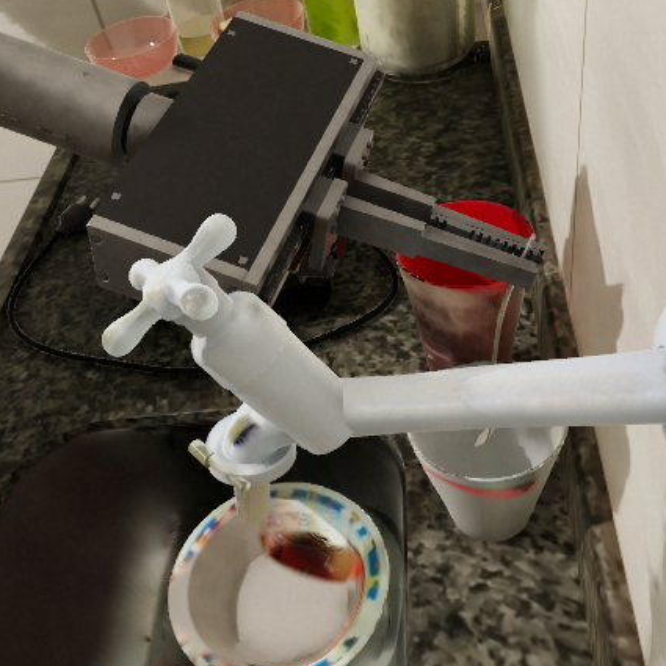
the white tap cross handle at (166, 281) camera range: 0.249 metres
the black power cord at (83, 213) camera range: 0.865 metres
the white dish at (311, 586) camera range: 0.654 metres
the spot at pixel (119, 649) camera range: 0.650 metres
the spot at pixel (143, 485) camera range: 0.707 metres
the spot at pixel (336, 521) camera range: 0.653 metres
the white tap cross handle at (166, 281) to the spot at pixel (49, 632) straight line: 0.506 metres
closer one (the spot at pixel (27, 65), the spot at pixel (285, 478)): the spot at pixel (27, 65)
